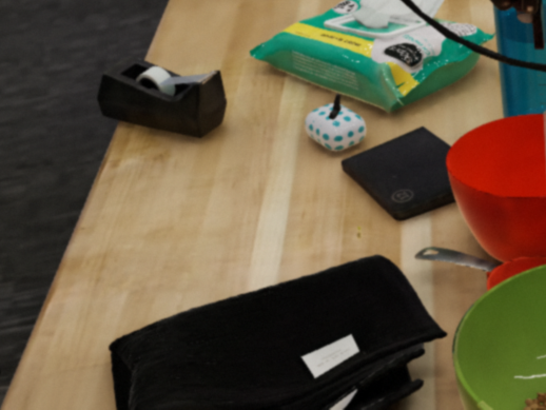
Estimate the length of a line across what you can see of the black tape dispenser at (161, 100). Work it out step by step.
Real size ≈ 6.4 cm
Opposite edges: (157, 129), (167, 69)
Size in the image = √((167 − 157)² + (129 − 69)²) = 61 px
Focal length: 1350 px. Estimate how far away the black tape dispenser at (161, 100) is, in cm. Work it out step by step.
Depth = focal length × real size ÷ size in the image = 1350 × 6.4 ÷ 61 = 141.6 cm
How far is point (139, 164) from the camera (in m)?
1.379
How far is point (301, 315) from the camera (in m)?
1.051
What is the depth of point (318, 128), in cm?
134.1
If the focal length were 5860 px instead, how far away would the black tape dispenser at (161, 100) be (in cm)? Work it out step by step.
Depth = focal length × real size ÷ size in the image = 5860 × 6.4 ÷ 61 = 614.8 cm
